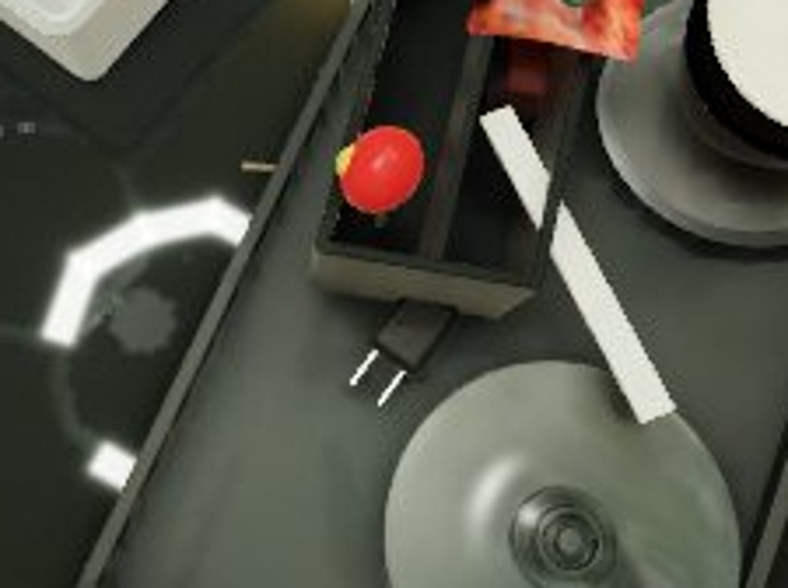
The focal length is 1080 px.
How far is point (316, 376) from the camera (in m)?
0.46
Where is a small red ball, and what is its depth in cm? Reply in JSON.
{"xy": [401, 159], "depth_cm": 38.2}
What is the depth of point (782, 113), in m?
0.39
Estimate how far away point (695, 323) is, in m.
0.47
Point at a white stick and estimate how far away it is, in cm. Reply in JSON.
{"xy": [590, 281], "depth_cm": 39.6}
